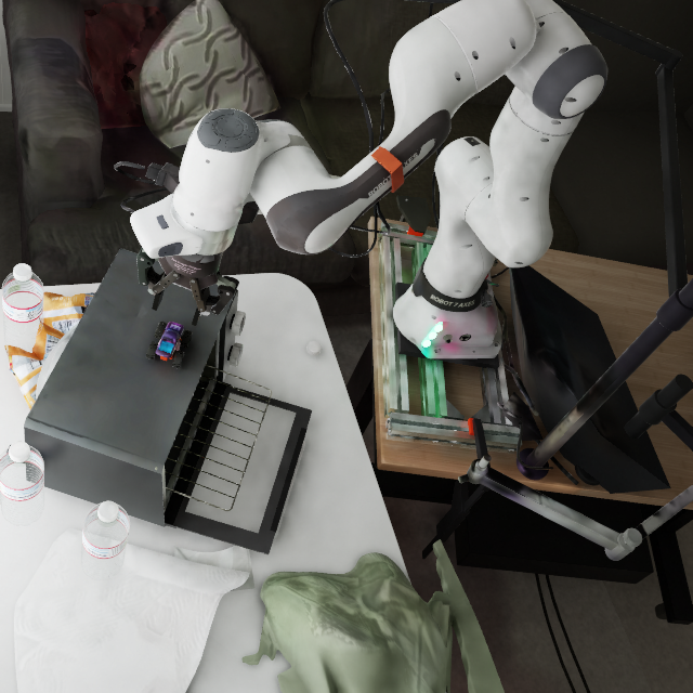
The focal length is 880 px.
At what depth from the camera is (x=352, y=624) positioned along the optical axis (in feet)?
4.33

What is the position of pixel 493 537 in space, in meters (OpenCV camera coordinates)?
(0.359, 0.467, 2.157)

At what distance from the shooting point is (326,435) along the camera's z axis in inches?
61.95

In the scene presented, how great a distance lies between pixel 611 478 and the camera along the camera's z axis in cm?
162.0

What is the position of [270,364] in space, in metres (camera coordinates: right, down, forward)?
(-0.141, 0.033, 1.629)

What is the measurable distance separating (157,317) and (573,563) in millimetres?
1312

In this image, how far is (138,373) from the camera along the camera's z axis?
130.4 centimetres

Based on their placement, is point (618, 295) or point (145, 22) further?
point (145, 22)

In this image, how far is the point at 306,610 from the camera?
1.33m

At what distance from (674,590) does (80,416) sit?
5.779ft

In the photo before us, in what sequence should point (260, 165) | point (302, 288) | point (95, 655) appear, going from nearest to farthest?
point (260, 165), point (95, 655), point (302, 288)

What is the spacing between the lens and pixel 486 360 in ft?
5.62

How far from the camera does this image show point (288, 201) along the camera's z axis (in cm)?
103.7

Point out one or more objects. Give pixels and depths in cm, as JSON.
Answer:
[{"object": "green cloth", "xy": [376, 610], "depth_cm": 136.8}, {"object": "water bottle", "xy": [27, 321], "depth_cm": 142.4}]

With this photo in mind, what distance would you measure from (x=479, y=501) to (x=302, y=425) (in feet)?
2.74

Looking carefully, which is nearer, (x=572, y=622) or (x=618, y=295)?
(x=618, y=295)

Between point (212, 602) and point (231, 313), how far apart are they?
1.490 feet

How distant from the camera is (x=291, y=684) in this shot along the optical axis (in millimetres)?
1302
